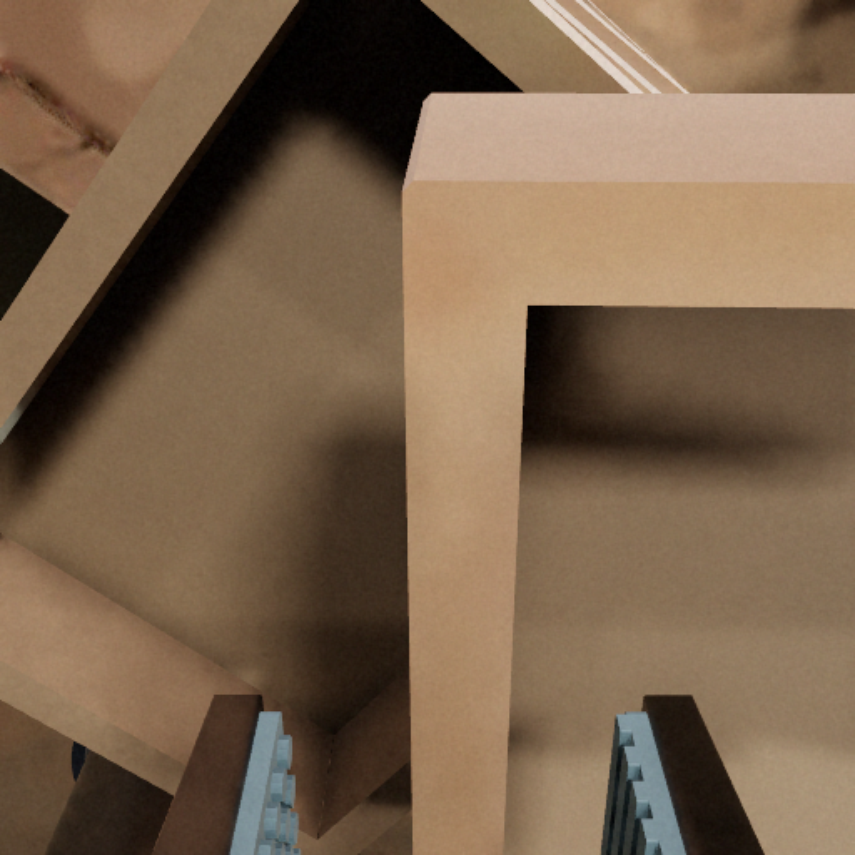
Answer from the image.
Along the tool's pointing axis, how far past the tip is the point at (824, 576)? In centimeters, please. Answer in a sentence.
Along where the gripper points, the separation between its tips and the point at (824, 576) is 3.6 centimeters.
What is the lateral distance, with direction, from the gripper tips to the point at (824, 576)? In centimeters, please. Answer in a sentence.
Seen from the wrist camera, the point at (824, 576) is offset from the fingertips by 5.0 centimeters to the right.
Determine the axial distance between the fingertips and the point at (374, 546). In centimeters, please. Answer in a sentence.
The approach depth from the fingertips to the point at (374, 546) is about 12.3 centimeters.
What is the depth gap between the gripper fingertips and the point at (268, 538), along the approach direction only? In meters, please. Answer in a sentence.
For the fingertips to be even with the point at (268, 538), the arm must advance 0.124 meters.
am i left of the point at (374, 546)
No.
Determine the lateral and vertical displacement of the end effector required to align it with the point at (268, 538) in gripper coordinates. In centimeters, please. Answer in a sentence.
The in-plane displacement from the gripper axis to the point at (268, 538) amounts to 4.0 centimeters to the left and 4.9 centimeters down.
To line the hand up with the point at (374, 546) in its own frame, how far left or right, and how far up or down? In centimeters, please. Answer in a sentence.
To center the point at (374, 546) on the tool axis, the gripper moves 1.5 centimeters to the left and 5.1 centimeters down.
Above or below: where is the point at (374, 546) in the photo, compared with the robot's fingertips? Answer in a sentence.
In the photo, the point at (374, 546) is above the robot's fingertips.
